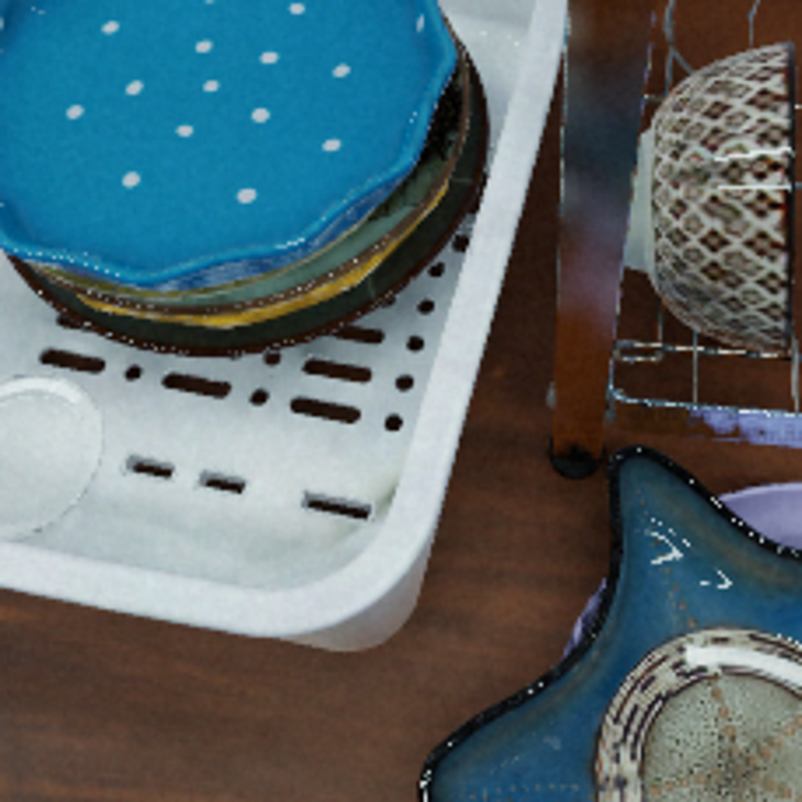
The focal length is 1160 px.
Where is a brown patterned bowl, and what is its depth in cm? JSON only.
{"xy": [737, 218], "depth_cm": 38.5}
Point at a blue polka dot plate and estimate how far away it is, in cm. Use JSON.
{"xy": [155, 117], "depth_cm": 44.2}
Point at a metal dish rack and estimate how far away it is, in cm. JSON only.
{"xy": [607, 92], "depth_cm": 27.1}
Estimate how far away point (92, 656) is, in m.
0.463
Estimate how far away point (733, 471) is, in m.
0.480
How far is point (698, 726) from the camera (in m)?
0.413
